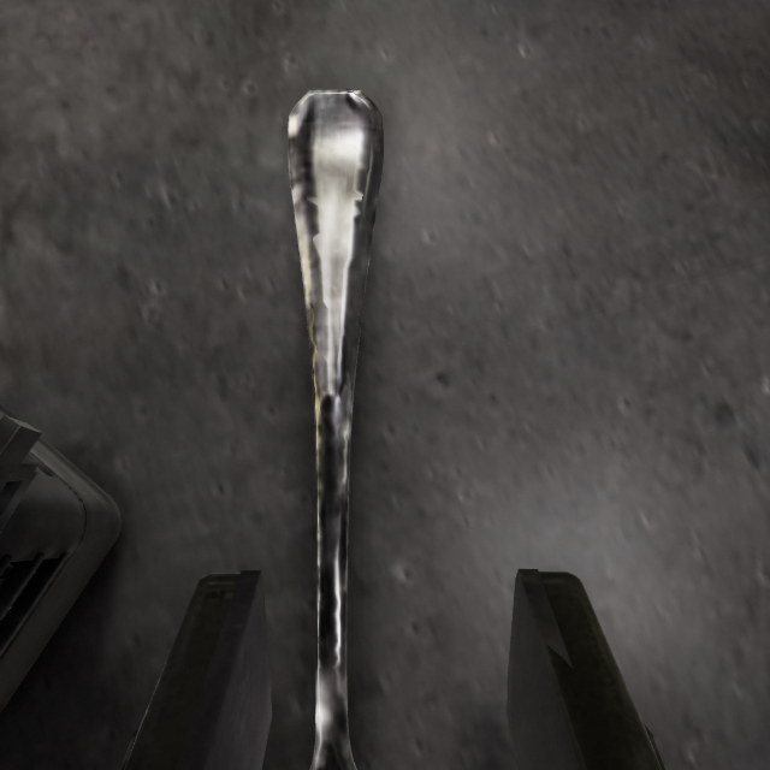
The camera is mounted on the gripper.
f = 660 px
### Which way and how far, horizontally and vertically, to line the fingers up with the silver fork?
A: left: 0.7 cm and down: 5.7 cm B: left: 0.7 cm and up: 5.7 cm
B: left: 0.7 cm and up: 5.7 cm

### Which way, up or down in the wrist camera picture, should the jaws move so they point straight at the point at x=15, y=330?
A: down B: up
B: up

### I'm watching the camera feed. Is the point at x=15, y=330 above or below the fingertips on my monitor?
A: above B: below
A: above

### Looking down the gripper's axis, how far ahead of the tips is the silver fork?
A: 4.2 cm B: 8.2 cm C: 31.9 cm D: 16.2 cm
B: 8.2 cm

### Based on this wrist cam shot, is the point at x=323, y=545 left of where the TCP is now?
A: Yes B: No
A: Yes

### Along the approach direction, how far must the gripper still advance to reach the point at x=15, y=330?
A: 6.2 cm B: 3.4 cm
A: 6.2 cm

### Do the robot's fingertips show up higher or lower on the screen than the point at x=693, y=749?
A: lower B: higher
B: higher

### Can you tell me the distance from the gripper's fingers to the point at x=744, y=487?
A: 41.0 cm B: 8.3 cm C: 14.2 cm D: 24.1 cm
B: 8.3 cm

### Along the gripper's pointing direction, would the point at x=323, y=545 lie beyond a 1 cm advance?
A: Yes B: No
A: Yes

